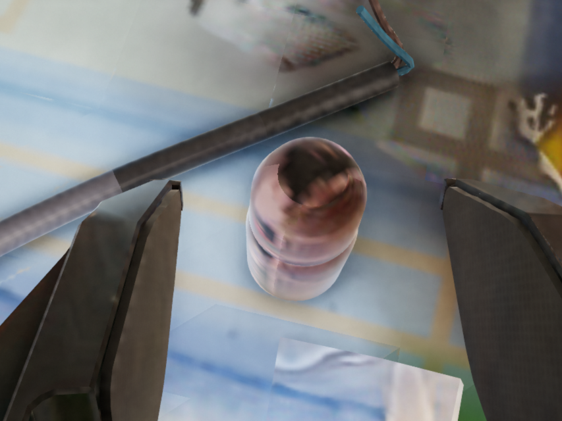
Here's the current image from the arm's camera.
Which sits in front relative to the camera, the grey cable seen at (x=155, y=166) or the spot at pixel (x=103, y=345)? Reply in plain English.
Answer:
the spot at pixel (x=103, y=345)
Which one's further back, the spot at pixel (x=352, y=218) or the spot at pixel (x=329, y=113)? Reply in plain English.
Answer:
The spot at pixel (x=329, y=113).
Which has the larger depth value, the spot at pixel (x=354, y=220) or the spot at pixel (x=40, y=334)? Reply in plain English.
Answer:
I'd go with the spot at pixel (x=354, y=220).
